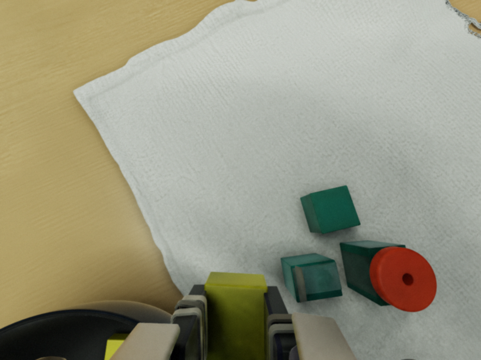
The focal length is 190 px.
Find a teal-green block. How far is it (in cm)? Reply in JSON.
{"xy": [310, 269], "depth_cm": 13.0}
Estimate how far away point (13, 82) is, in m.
0.202
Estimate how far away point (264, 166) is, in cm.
18.2
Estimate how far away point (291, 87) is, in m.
0.202
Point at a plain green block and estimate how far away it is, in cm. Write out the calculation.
Location: (337, 204)
Endpoints: (305, 216), (353, 204)
Size in pixels = √((353 − 305)² + (216 − 204)²) = 49 px
Real size ≈ 3.8 cm
Depth = focal length × real size / size in pixels = 190 × 3.8 / 49 = 14.7 cm
